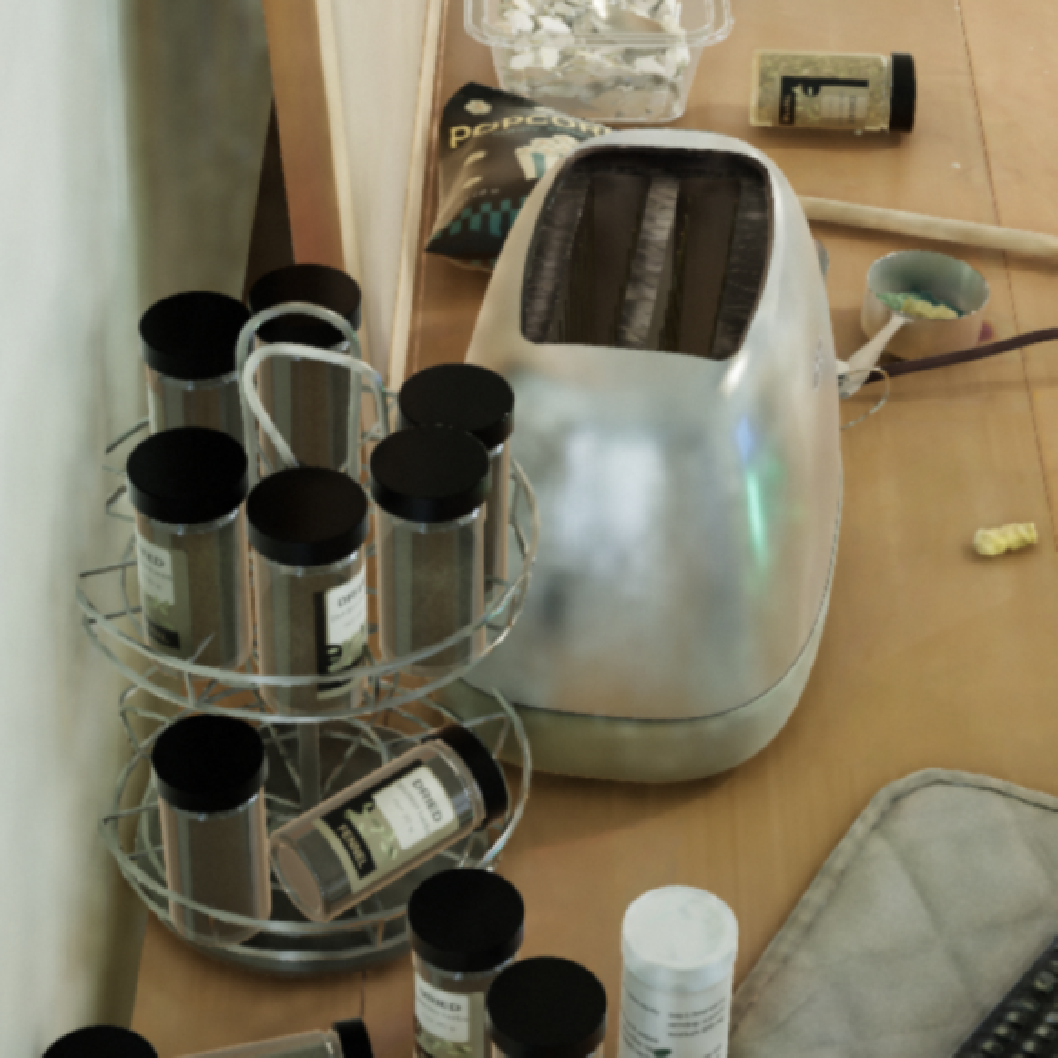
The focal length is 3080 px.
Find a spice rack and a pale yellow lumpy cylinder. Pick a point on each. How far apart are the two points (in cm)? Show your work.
Spice rack: at (337, 763), depth ≈ 128.5 cm
Pale yellow lumpy cylinder: at (1007, 539), depth ≈ 141.4 cm
Offset in the image plane ≈ 31.6 cm
Depth offset = 141.4 − 128.5 = 12.9 cm
Distance = √(offset in the image plane² + depth offset²) = √(31.6² + 12.9²) = 34.1 cm
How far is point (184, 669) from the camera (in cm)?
109.4
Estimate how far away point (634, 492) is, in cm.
121.1
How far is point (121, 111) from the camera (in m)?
1.20
